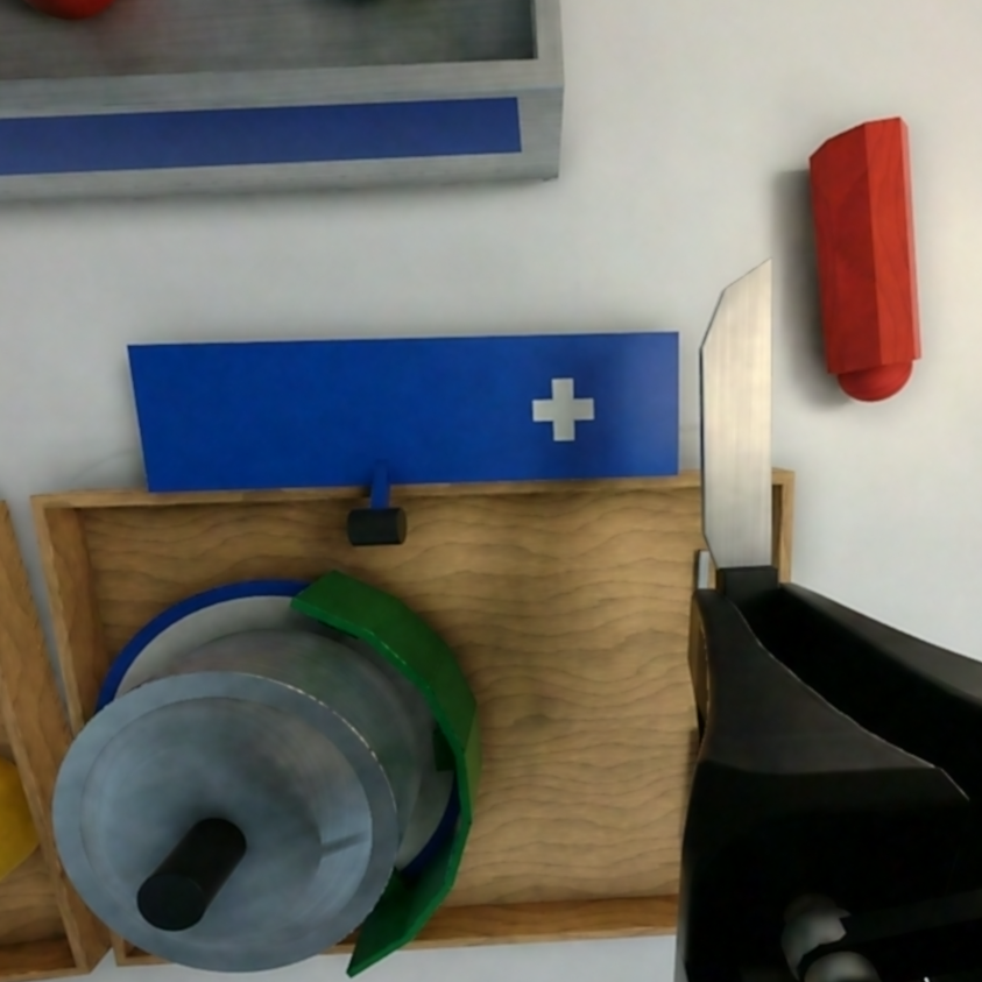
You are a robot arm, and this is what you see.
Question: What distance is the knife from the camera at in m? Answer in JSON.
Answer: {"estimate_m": 0.117}

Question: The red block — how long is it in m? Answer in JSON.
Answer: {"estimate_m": 0.077}

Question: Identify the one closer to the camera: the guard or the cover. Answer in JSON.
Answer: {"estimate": "cover"}

